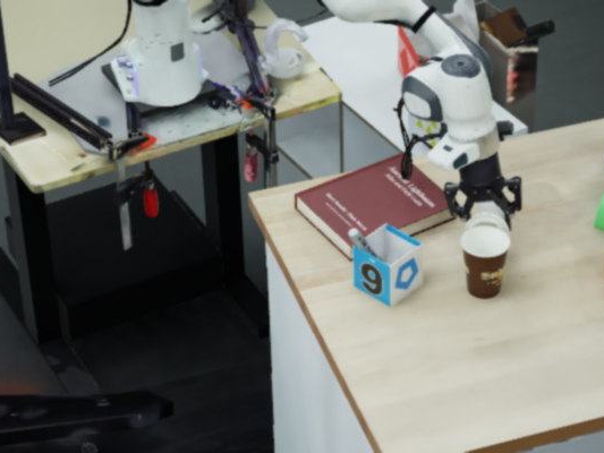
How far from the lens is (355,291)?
3.587 m

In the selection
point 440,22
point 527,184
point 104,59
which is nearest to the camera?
point 440,22

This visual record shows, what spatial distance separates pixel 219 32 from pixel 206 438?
0.944 metres

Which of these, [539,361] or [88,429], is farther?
[88,429]

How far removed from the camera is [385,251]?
11.908 feet

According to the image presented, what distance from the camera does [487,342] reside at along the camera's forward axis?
3465 millimetres

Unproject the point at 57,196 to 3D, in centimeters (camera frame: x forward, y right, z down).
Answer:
(533.5, -65.8, -8.1)

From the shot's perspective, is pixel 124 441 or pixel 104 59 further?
pixel 124 441

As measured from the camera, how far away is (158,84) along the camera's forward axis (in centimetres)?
401.0

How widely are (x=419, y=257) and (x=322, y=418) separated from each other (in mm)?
402

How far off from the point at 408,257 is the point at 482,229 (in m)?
0.146

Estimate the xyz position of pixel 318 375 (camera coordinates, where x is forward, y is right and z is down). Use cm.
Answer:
(370.3, 3.2, 27.8)

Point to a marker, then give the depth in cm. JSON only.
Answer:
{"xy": [358, 241], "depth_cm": 352.2}

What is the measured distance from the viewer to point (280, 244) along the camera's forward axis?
3.706m

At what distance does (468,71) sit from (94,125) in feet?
2.954

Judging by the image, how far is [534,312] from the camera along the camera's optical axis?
138.90 inches

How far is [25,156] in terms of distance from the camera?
3975 mm

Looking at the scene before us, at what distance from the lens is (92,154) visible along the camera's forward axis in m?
3.976

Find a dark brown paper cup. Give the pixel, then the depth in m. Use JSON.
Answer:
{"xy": [490, 262], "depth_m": 3.498}
